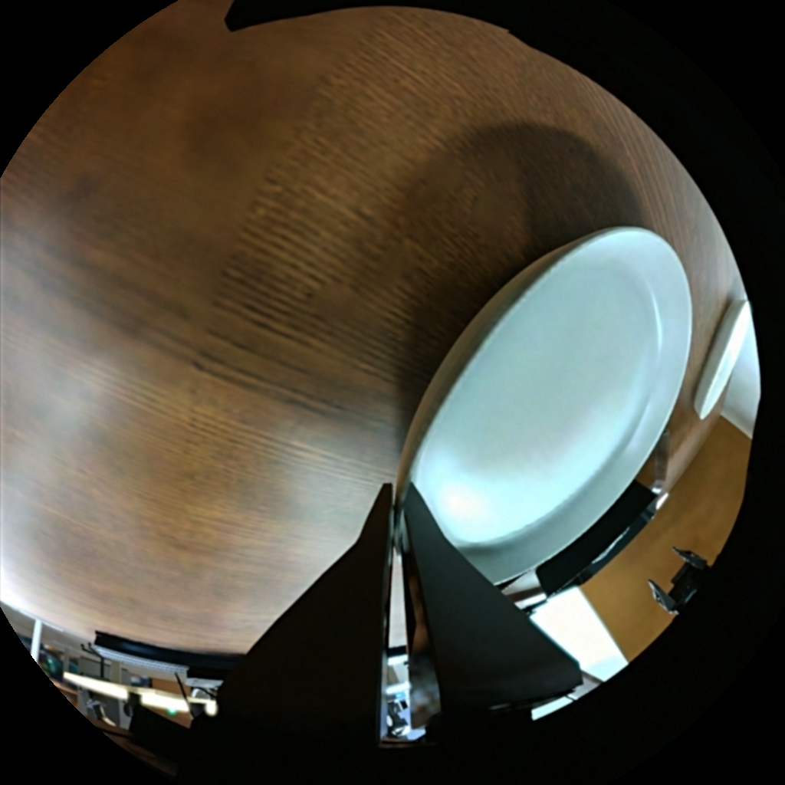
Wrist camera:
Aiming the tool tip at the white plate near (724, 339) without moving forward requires 38 cm right and 4 cm up.
